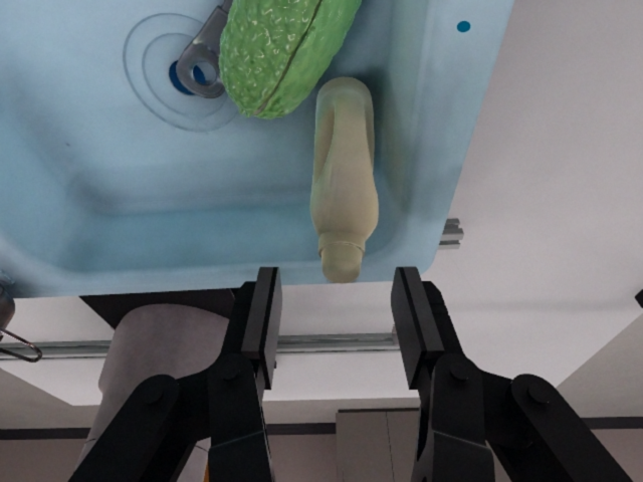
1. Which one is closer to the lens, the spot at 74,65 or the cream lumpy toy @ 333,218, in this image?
The cream lumpy toy @ 333,218
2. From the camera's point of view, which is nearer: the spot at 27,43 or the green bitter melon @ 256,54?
The green bitter melon @ 256,54
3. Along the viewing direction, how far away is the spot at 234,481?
69 millimetres
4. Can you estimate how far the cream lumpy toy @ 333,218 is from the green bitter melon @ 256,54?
69 millimetres
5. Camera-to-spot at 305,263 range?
197 millimetres
